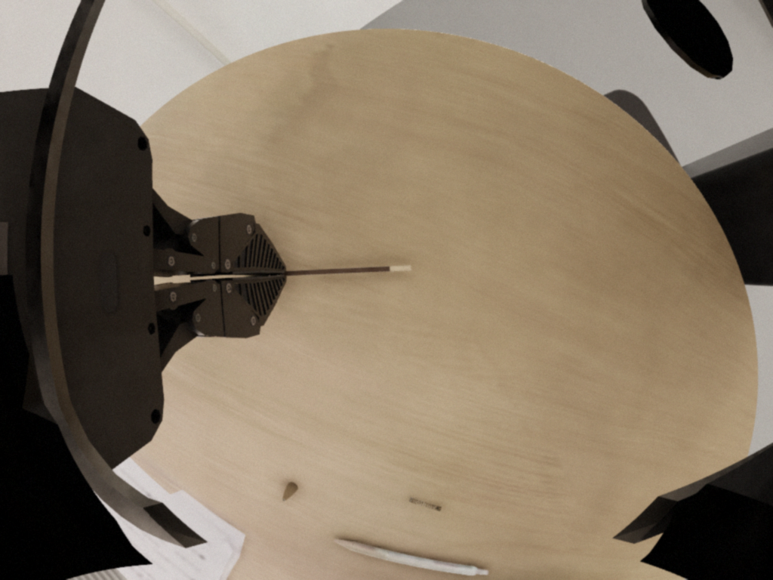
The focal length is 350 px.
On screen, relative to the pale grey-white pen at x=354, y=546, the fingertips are higher.
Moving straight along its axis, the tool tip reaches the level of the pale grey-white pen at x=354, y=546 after 0.015 metres.
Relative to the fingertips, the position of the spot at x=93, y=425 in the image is lower.
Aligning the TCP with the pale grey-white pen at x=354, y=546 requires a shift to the right.
